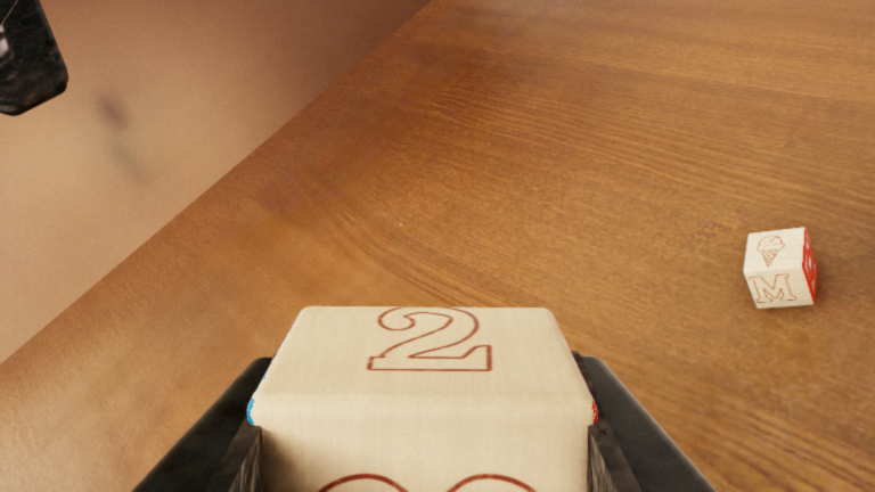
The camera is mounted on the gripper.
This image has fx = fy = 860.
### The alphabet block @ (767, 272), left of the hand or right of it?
Right

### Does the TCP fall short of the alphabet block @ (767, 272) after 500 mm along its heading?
No

